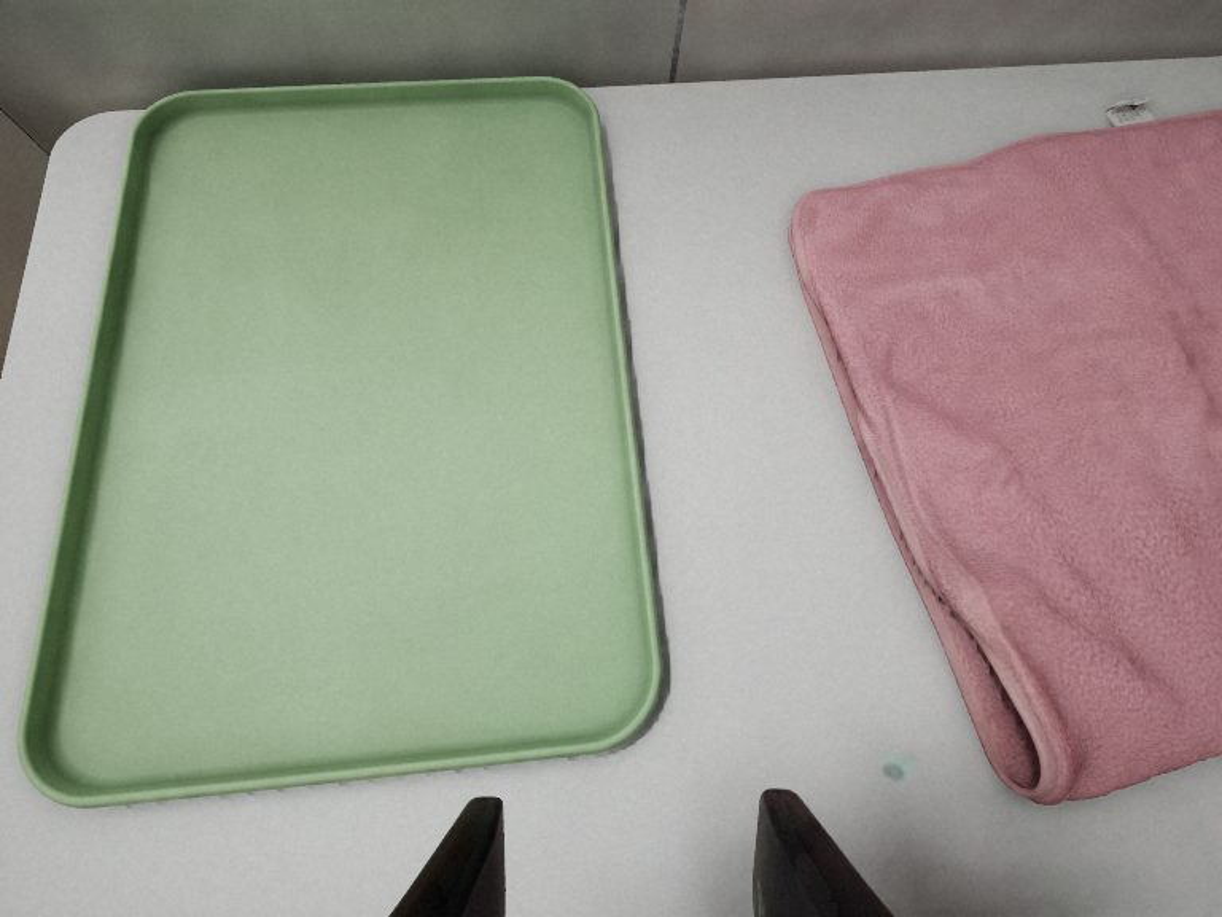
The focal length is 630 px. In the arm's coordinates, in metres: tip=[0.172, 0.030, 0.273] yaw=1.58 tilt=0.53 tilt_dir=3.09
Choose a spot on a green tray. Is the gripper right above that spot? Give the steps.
Green tray: pixel (249, 503)
Going straight down, the gripper lands at: (603, 730)
Offset right in the image ≈ -0.170 m
Offset up in the image ≈ 0.100 m
Image right, in the arm's axes = (cos(yaw), sin(yaw)) = (cos(1.58), sin(1.58)) = (-0.009, 1.000)
Image up, in the arm's axes = (-sin(yaw), cos(yaw)) = (-1.000, -0.009)
Move = offset right × image right + offset up × image up = -0.170 × (-0.009, 1.000) + 0.100 × (-1.000, -0.009) = (-0.098, -0.171) m
Target = tip + move = (0.172, 0.030) + (-0.098, -0.171) = (0.074, -0.141) m
Length of the move = √((-0.098)² + (-0.171)²) = 0.197 m
Lined up (within 0.02 m)? 0.197 ≥ 0.02, so no
